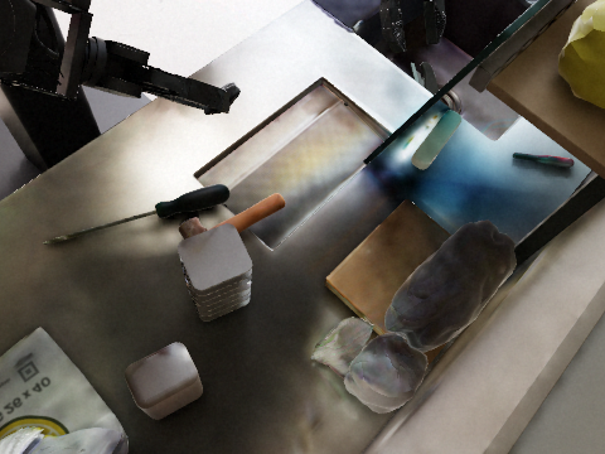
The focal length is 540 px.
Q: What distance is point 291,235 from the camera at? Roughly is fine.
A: 0.82 m
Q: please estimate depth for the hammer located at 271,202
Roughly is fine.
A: 0.80 m
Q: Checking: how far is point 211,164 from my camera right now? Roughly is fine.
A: 0.86 m
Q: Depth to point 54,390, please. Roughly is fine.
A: 0.67 m
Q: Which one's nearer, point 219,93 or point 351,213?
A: point 219,93
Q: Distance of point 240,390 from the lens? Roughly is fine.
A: 0.71 m
